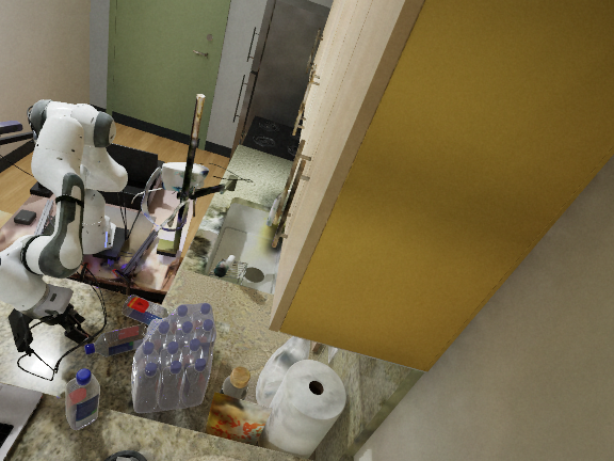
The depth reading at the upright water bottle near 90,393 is 84.2 cm.
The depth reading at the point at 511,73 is 46.6 cm.
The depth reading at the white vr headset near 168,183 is 159.7 cm.
